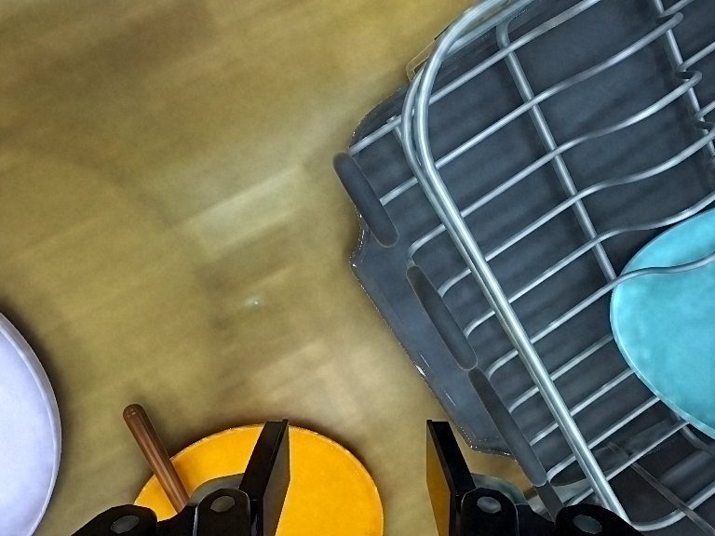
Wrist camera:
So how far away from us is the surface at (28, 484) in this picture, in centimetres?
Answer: roughly 27.7 centimetres
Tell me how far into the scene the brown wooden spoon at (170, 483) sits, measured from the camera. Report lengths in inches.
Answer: roughly 10.8 inches
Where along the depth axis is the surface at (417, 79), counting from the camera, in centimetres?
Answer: roughly 18.6 centimetres
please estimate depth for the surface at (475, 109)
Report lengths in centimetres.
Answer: roughly 25.2 centimetres
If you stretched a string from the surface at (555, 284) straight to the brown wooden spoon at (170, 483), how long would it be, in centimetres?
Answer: roughly 28.1 centimetres
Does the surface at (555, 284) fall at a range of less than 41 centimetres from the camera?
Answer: yes
